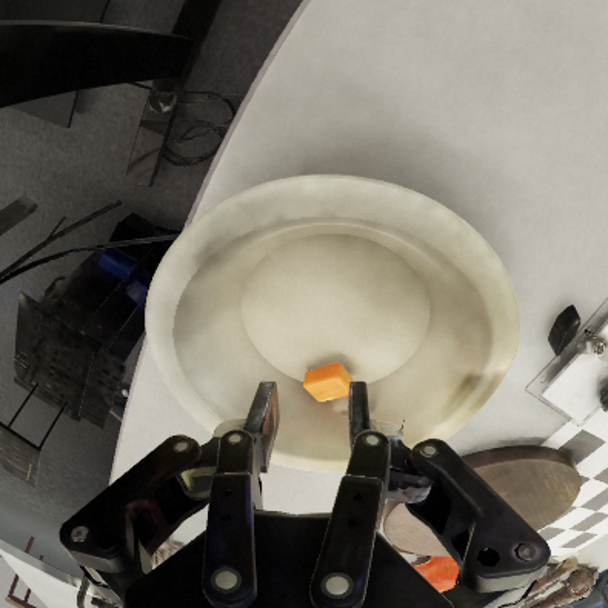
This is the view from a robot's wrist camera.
Estimate how much forward motion is left before the fingertips draw even with the small orange block seen at (330, 382). Use a full sentence.
Looking down the gripper's axis, the fingertips are behind the small orange block seen at (330, 382) by 0.8 in.
sideways move needed to align with the small orange block seen at (330, 382)? Use a full sentence.
I need to move sideways to line up with the small orange block seen at (330, 382), and the move is 0.3 in to the right.
In 3D, how far are the fingertips from the spot at (377, 248)? Tell me briefly.
Distance from the fingertips to the spot at (377, 248): 2.8 in.
